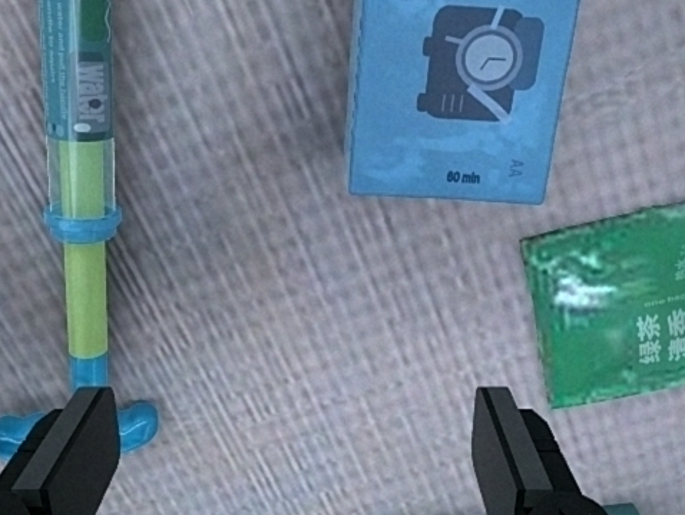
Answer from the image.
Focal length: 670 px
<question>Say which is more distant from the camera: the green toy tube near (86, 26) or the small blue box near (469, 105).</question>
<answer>The green toy tube.</answer>
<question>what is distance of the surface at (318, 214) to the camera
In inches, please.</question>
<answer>12.5 inches.</answer>
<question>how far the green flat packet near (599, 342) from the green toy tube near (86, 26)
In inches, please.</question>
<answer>10.8 inches.</answer>
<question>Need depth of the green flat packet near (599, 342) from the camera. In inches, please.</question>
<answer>13.2 inches.</answer>
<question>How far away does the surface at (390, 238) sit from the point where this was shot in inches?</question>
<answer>12.7 inches.</answer>
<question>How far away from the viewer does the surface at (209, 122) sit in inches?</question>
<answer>11.8 inches.</answer>
